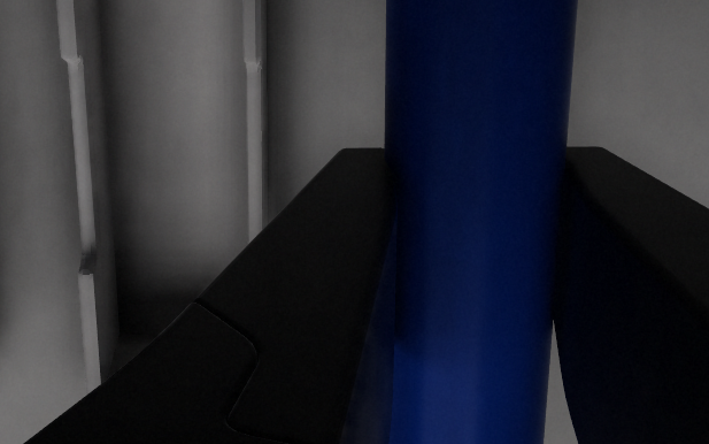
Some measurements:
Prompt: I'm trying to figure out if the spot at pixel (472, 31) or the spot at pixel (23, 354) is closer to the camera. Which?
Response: The spot at pixel (472, 31).

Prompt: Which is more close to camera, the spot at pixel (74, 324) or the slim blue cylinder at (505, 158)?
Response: The slim blue cylinder at (505, 158).

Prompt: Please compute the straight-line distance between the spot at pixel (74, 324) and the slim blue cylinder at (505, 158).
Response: Around 68 mm.

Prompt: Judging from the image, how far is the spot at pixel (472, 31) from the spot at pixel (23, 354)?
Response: Around 78 mm.

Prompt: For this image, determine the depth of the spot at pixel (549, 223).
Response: Around 102 mm.

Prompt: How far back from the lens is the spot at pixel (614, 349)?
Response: Around 91 mm.

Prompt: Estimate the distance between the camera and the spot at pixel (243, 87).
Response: Around 135 mm.

